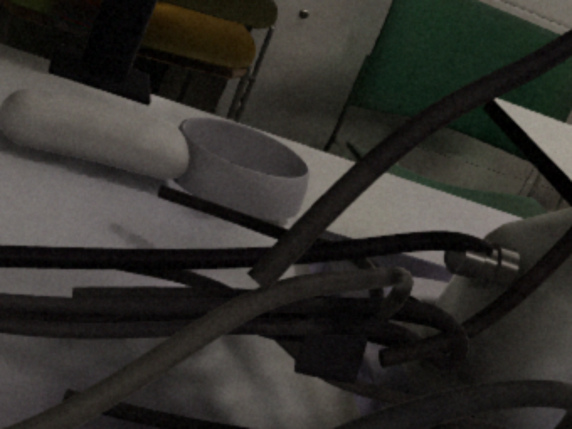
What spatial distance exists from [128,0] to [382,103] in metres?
1.192

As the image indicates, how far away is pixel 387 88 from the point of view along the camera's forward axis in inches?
68.35

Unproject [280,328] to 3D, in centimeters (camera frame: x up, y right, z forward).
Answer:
(-4.3, -0.2, 34.5)

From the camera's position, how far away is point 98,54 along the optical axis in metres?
0.613

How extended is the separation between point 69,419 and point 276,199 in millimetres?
317

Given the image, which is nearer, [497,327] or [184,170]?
[497,327]

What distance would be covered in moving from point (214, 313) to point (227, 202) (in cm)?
28.5

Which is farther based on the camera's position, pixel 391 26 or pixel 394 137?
pixel 391 26

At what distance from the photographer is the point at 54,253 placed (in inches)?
13.41

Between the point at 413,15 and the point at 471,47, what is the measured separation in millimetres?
157

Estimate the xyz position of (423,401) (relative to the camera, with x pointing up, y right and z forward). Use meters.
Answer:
(-0.039, 0.029, 0.193)

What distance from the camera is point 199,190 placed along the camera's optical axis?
0.511m

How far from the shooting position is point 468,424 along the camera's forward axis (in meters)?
0.352

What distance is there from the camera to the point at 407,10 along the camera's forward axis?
1.670 meters

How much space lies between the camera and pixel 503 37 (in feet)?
5.789

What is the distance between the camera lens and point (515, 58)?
1.786 metres

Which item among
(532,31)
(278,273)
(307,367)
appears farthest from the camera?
(532,31)

